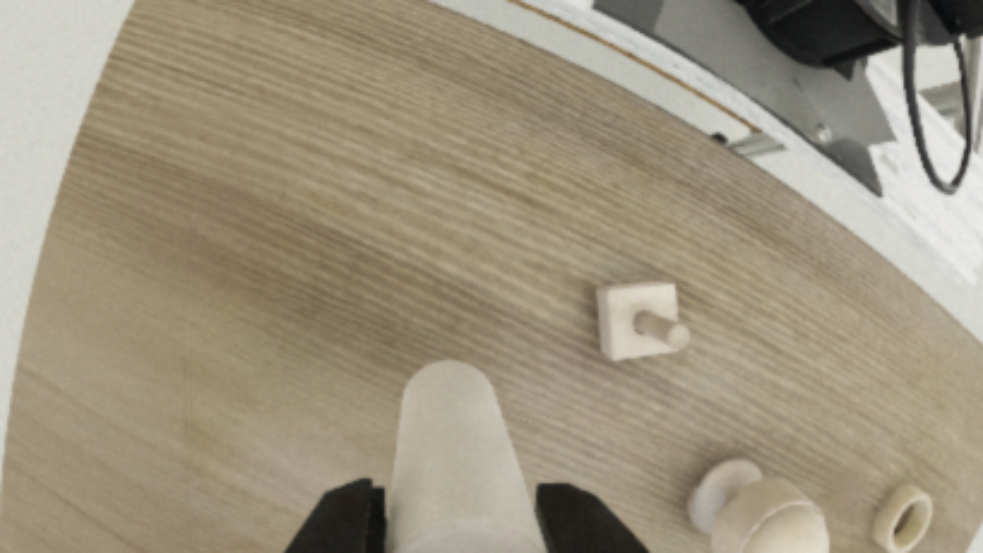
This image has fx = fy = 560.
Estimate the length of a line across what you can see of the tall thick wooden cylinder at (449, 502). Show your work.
Actual size: about 2.7 cm
Edges: (389, 502), (530, 502)
Apparent size = 530 - 389 = 141 px
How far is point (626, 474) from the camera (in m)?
0.241
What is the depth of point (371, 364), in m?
0.237
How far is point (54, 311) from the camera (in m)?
0.240
